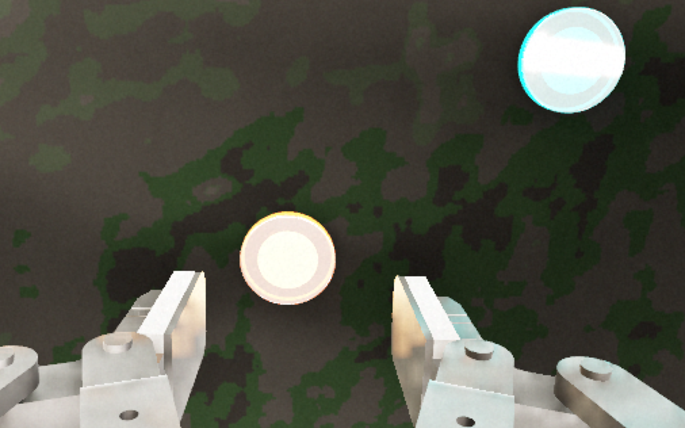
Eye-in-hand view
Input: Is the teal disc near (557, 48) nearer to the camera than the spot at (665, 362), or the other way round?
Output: the teal disc near (557, 48)
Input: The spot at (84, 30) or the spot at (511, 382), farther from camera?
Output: the spot at (84, 30)
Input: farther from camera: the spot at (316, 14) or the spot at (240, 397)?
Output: the spot at (240, 397)
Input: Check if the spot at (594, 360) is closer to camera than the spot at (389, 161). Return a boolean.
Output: true
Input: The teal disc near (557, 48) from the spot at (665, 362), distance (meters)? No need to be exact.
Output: 0.11m
